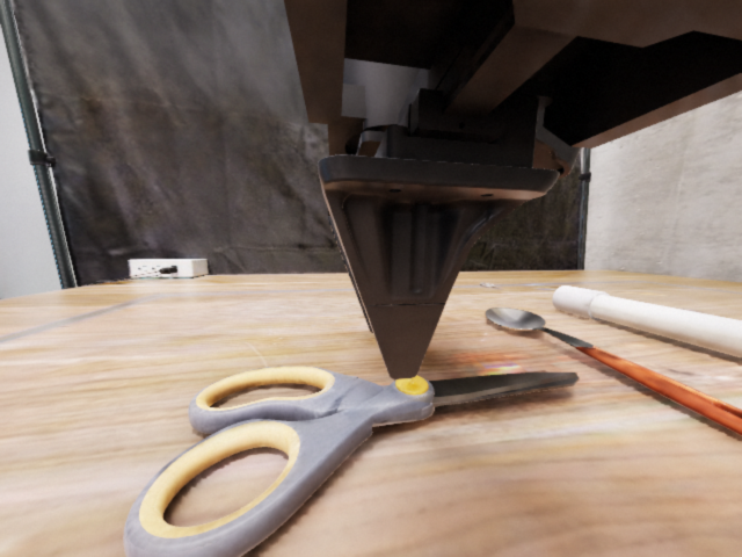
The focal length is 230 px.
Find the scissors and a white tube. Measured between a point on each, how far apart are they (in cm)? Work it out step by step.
Scissors: pixel (336, 431), depth ≈ 9.2 cm
White tube: pixel (730, 339), depth ≈ 17.0 cm
Gap in the image plane ≈ 27.8 cm
Depth gap = 17.0 - 9.2 = 7.8 cm
Total distance = sqrt(gap in the image plane^2 + depth gap^2) = sqrt(27.8^2 + 7.8^2) = 28.9 cm
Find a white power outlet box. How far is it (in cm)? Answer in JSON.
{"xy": [136, 268], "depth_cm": 56.1}
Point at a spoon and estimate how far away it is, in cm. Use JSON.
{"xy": [515, 317], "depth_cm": 25.7}
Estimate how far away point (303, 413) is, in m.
0.104
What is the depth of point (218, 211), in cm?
63.4
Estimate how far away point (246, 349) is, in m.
0.189
